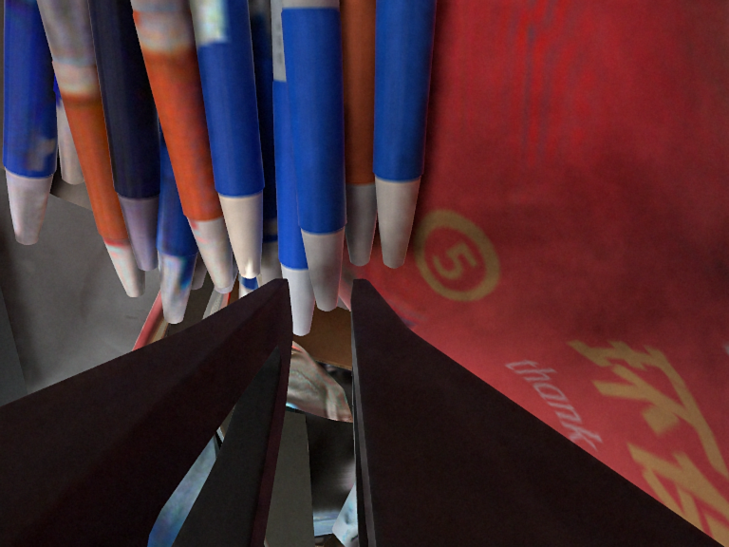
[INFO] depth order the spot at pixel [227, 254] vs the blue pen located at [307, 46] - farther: spot at pixel [227, 254]
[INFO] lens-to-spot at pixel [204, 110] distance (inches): 3.5
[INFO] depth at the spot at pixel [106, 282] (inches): 27.4
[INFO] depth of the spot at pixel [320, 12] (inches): 2.9
